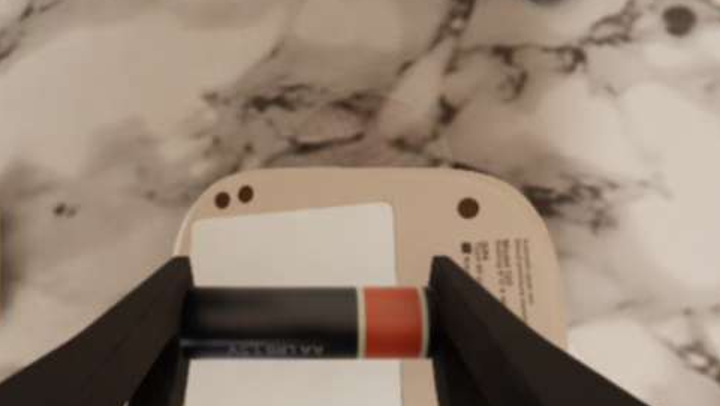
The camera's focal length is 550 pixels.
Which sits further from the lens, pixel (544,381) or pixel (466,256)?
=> Pixel (466,256).
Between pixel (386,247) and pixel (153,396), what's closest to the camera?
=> Pixel (153,396).
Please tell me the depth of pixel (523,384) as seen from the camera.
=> 66mm.
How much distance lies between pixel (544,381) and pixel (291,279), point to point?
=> 110mm.
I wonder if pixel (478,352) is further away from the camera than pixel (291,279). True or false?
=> False.
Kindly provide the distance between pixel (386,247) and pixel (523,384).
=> 94mm.
